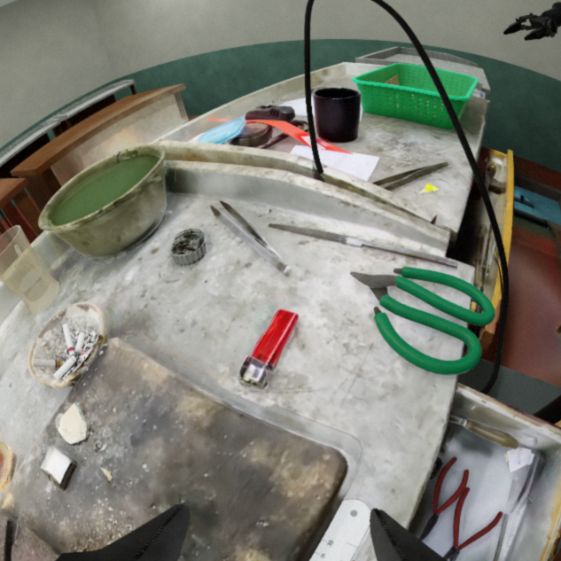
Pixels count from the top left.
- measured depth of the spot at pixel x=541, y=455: 12.2 inches
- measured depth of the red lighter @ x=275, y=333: 9.8 inches
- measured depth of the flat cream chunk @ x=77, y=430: 7.1 inches
